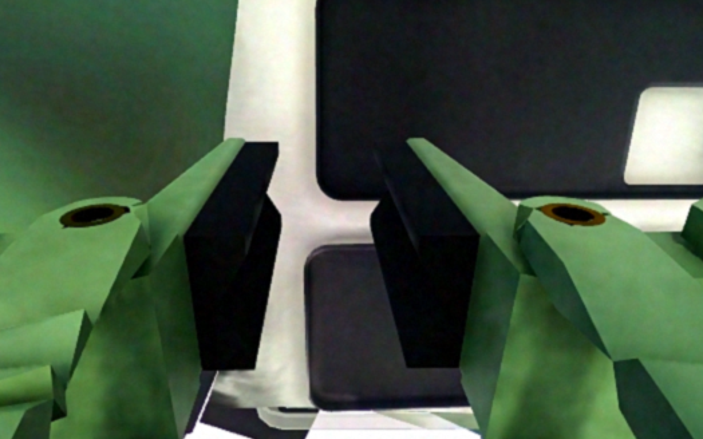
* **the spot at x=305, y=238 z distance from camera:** 7.3 inches.
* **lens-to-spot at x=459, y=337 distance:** 2.4 inches.
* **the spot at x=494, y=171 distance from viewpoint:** 7.0 inches.
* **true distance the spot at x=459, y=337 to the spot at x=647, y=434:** 1.4 inches.
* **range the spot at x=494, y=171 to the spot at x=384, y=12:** 3.0 inches.
